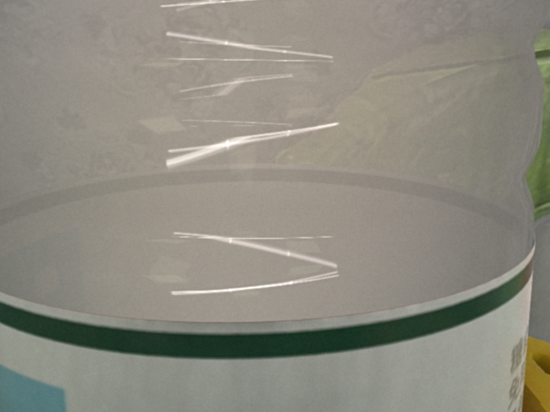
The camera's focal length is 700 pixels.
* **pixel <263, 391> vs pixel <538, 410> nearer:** Pixel <263, 391>
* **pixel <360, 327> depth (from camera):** 2 inches
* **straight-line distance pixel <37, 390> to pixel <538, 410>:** 2 inches
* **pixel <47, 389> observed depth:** 2 inches
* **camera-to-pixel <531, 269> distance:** 3 inches
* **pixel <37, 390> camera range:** 2 inches
